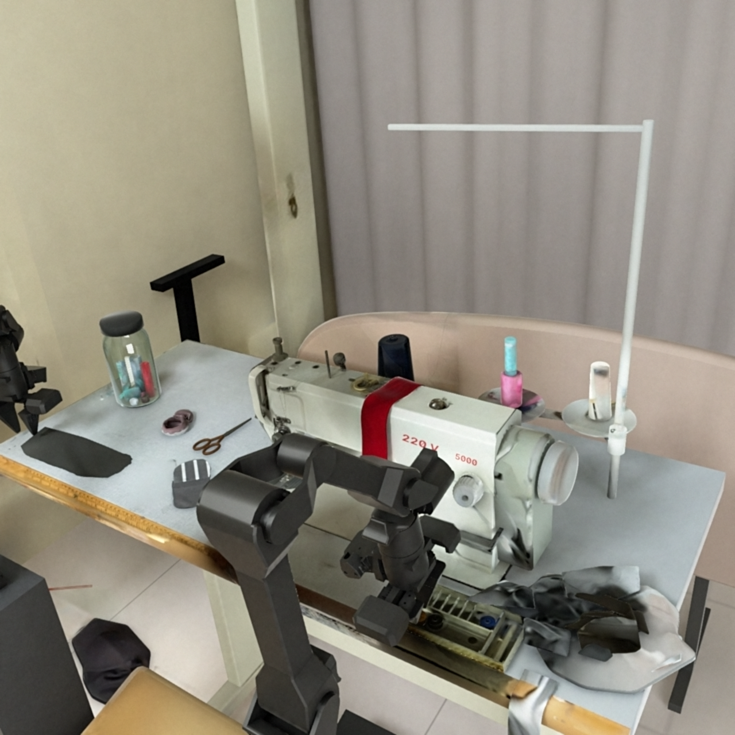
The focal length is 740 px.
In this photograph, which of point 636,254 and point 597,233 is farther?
point 597,233

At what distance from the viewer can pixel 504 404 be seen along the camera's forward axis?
1291 millimetres

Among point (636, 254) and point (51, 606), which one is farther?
point (51, 606)

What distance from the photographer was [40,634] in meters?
1.171

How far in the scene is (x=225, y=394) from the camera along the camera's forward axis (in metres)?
1.641

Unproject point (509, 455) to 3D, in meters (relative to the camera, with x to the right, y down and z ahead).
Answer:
(0.188, 0.117, 0.990)

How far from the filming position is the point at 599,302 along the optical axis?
273.9 centimetres

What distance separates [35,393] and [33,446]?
0.115 meters

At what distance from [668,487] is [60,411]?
1.237 metres

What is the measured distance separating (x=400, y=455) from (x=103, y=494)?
0.584m

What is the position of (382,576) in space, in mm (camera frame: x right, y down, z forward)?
(19, 265, 944)

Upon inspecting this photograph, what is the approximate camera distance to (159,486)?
4.430 ft

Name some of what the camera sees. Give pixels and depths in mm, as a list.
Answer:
- dark fabric scrap (616, 637): 925 mm
- thread stand (569, 414): 1259 mm

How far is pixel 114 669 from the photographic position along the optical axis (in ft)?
6.342

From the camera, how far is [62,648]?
47.78 inches

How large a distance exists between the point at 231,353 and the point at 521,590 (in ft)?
3.400

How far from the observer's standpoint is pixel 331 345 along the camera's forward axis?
6.312ft

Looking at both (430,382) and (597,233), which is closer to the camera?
(430,382)
